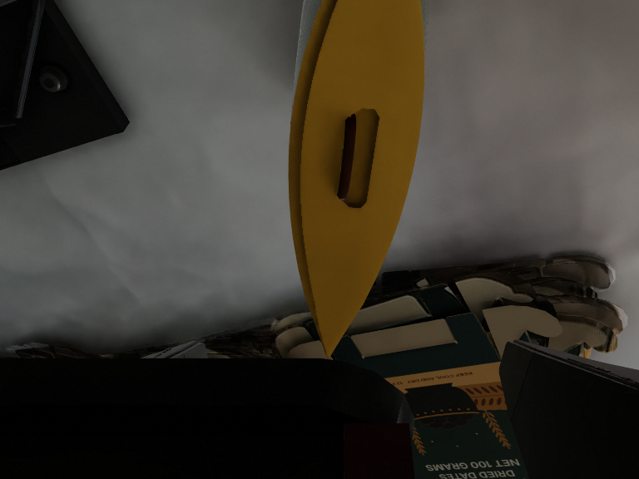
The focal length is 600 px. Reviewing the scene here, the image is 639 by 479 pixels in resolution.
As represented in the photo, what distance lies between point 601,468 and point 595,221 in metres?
0.28

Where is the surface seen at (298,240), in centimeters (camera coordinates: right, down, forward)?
(-0.7, 0.0, 19.5)

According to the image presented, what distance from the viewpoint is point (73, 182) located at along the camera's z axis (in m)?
0.36

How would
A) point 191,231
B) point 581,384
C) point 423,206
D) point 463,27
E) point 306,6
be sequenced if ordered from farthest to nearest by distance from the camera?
point 191,231, point 423,206, point 463,27, point 306,6, point 581,384

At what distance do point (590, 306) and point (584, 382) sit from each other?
27.2cm

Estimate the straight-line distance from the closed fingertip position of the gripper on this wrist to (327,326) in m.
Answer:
0.06

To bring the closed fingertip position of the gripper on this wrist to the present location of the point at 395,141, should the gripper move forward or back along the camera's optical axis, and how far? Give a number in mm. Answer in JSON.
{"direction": "forward", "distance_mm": 29}

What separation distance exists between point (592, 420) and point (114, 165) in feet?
1.00

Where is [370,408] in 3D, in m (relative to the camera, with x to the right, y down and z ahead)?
(0.002, 0.007, 0.026)

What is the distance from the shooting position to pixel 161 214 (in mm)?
366

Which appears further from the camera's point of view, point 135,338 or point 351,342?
point 135,338

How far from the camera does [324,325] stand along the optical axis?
0.20m

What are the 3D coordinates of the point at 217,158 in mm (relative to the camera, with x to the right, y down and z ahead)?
(-57, -45, 337)

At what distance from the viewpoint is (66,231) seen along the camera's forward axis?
380 mm

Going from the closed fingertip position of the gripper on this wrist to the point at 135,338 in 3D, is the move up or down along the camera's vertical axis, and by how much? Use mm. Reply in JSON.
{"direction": "down", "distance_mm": 49}

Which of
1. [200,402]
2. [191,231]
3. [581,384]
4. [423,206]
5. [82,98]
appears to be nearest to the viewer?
[200,402]

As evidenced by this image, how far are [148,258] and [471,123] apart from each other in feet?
0.71

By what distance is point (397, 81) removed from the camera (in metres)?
0.16

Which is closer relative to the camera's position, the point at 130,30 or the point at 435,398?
the point at 130,30

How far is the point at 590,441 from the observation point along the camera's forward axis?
0.321ft

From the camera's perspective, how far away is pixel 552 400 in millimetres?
113

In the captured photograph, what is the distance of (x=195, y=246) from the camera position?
38.0 centimetres

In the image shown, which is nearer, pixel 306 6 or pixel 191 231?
pixel 306 6

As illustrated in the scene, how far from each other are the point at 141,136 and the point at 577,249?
26.4cm

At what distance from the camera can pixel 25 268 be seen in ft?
1.32

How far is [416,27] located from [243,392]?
0.14 metres

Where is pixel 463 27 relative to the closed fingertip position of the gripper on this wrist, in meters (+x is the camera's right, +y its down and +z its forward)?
(0.060, -0.123, 0.139)
